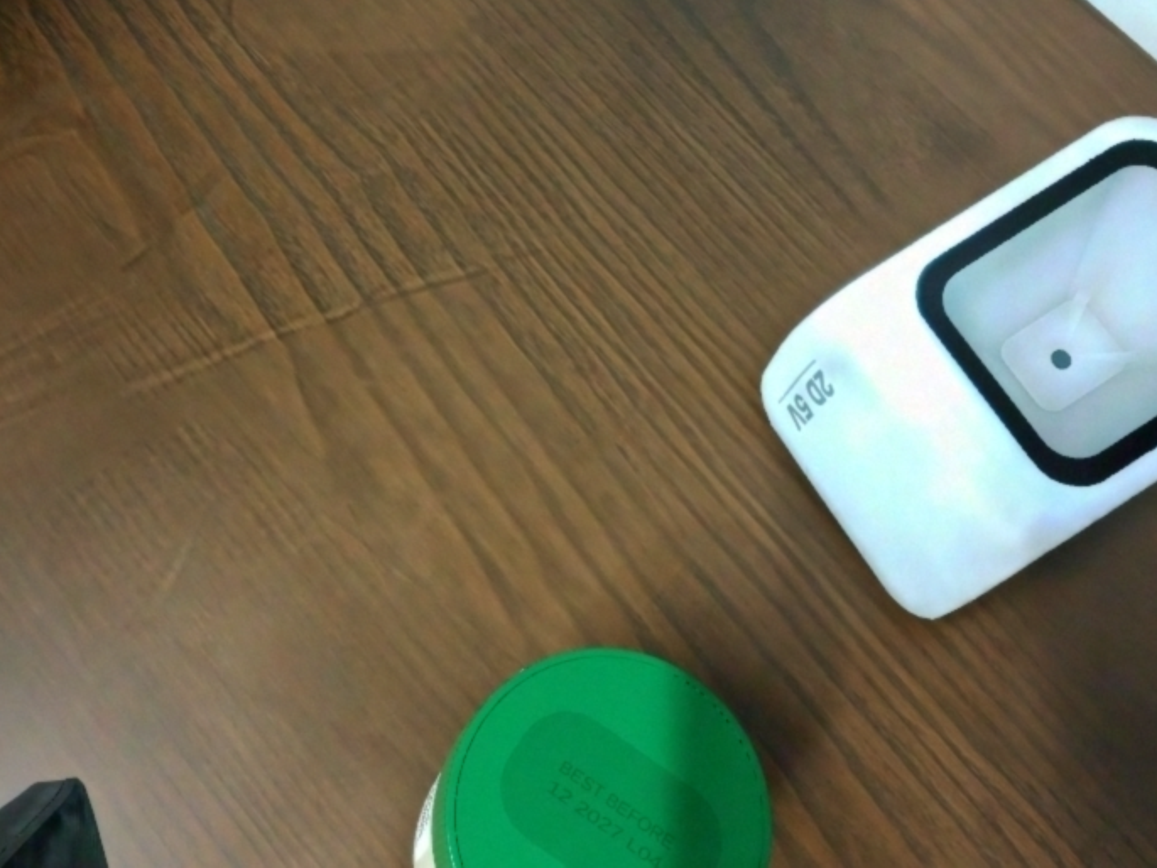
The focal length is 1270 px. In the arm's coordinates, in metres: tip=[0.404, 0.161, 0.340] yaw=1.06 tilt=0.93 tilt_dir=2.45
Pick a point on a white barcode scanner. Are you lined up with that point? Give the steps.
White barcode scanner: pixel (1149, 350)
Spot straight below the gripper: below the picture
Error right in the picture: about 0.209 m
Error up in the picture: about 0.150 m
Picture right, in the arm's axes = (cos(yaw), sin(yaw)) = (cos(1.06), sin(1.06)) = (0.489, 0.872)
Picture up, in the arm's axes = (-sin(yaw), cos(yaw)) = (-0.872, 0.489)
Move = error right * picture right + error up * picture up = 0.209 * (0.489, 0.872) + 0.150 * (-0.872, 0.489) = (-0.029, 0.256) m
Target = tip + move = (0.404, 0.161) + (-0.029, 0.256) = (0.375, 0.417) m
Length of the move = sqrt((-0.029)^2 + 0.256^2) = 0.258 m
Lined up (within 0.02 m)? 0.258 >= 0.02, so no
